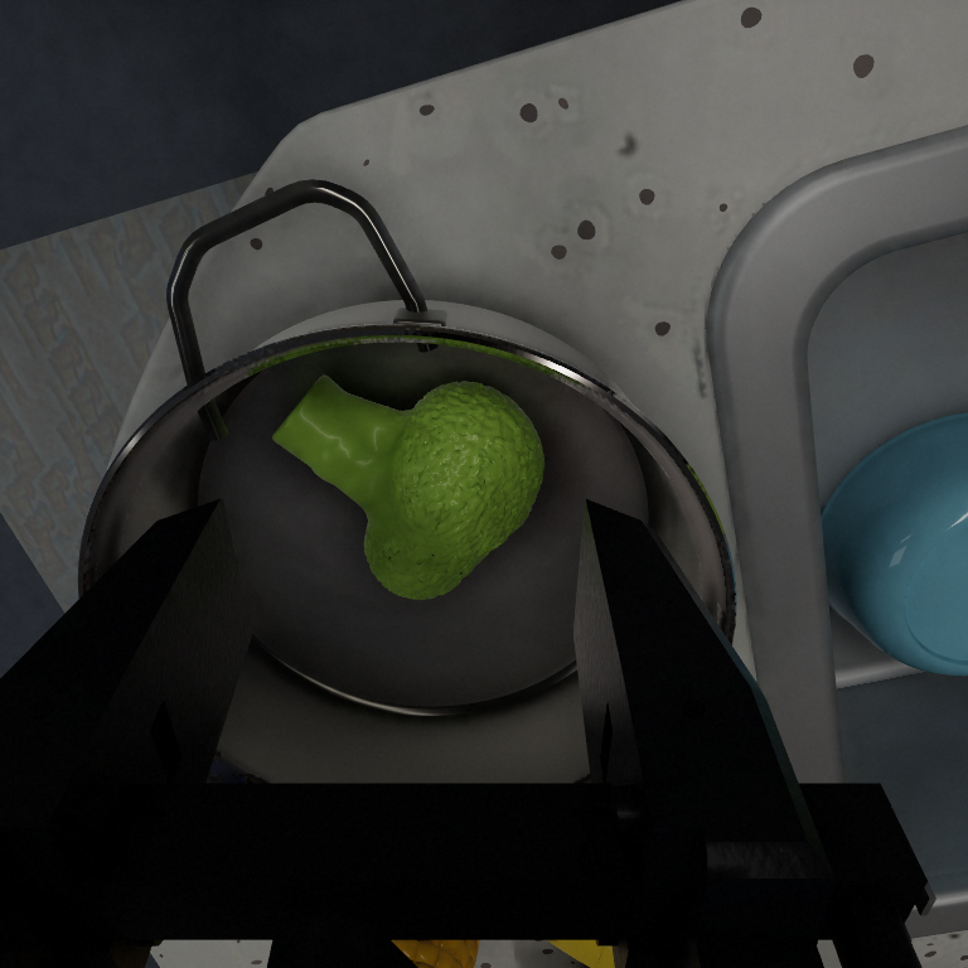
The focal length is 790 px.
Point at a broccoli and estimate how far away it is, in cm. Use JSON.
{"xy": [490, 464], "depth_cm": 11.9}
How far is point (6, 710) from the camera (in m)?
0.074
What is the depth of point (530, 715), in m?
0.161
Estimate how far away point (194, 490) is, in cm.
14.3
